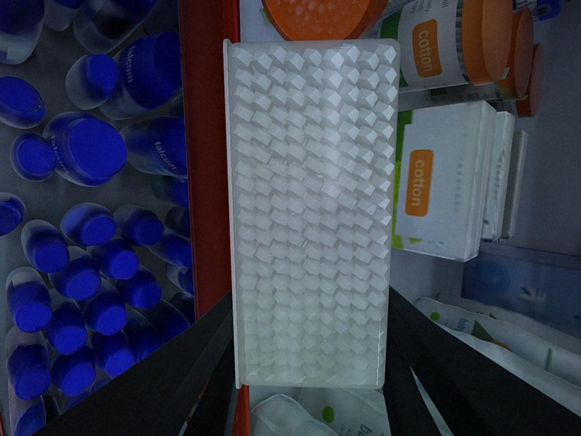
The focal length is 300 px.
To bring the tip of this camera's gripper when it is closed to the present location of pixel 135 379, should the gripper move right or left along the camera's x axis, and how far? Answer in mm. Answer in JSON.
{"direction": "left", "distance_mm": 37}

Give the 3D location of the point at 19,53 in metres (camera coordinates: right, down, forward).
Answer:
(-0.255, -0.155, 0.283)

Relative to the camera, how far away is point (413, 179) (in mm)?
220

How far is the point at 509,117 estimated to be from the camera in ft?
0.777

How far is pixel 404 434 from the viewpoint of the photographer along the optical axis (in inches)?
3.18

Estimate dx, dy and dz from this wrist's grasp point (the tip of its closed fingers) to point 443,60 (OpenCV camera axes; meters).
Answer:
(0.090, -0.127, 0.077)

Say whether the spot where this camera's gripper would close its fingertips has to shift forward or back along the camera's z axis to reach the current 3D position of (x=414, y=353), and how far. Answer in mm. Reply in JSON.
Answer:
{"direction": "back", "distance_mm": 43}

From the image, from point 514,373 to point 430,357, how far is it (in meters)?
0.230

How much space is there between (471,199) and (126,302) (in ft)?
1.208

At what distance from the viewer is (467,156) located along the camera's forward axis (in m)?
0.195

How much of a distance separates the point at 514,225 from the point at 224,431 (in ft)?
1.095

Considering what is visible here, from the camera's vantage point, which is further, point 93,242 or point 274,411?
point 93,242

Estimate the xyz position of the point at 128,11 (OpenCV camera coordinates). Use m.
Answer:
(-0.145, -0.186, 0.271)

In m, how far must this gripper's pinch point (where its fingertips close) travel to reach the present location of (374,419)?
0.122

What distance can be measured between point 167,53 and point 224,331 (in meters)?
0.261

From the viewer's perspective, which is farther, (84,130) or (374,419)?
(84,130)

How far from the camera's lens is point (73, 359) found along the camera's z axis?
0.318m

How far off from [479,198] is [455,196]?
0.058ft

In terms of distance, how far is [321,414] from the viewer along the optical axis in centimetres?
19.9

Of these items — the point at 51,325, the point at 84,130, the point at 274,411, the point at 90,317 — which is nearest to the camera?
the point at 274,411

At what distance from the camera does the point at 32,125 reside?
29.7 centimetres

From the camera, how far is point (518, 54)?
229 mm

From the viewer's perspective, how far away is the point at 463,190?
7.78 inches

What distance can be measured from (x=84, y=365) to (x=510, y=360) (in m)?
0.393

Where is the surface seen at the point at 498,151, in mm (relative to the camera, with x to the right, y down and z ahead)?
(162, -52, 235)

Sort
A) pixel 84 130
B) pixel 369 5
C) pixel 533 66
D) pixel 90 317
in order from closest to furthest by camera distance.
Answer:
1. pixel 369 5
2. pixel 84 130
3. pixel 533 66
4. pixel 90 317

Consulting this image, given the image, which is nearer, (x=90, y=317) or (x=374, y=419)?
(x=374, y=419)
